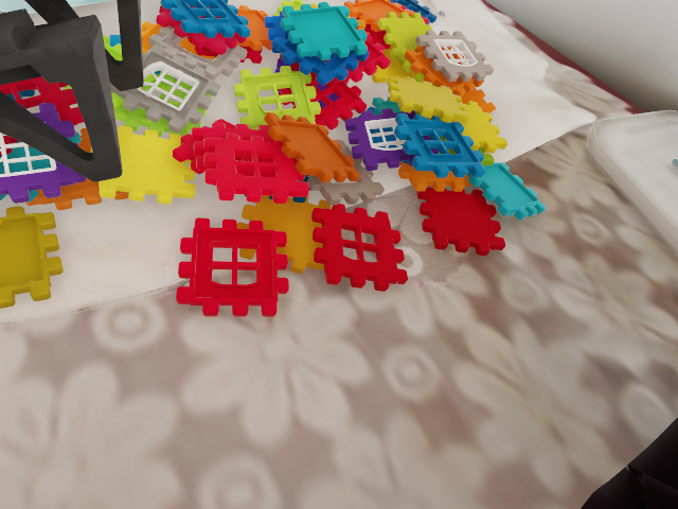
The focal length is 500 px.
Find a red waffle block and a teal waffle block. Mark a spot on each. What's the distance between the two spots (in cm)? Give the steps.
Red waffle block: pixel (263, 291), depth ≈ 25.7 cm
Teal waffle block: pixel (319, 24), depth ≈ 35.8 cm
Offset across the image ≈ 18.5 cm
Depth offset = 35.8 - 25.7 = 10.1 cm
Straight-line distance = sqrt(offset across the image^2 + depth offset^2) = sqrt(18.5^2 + 10.1^2) = 21.1 cm
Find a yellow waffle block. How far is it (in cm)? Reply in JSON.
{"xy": [22, 246], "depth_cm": 24.2}
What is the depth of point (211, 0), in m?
0.369
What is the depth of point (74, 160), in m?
0.221
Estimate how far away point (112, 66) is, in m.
0.273
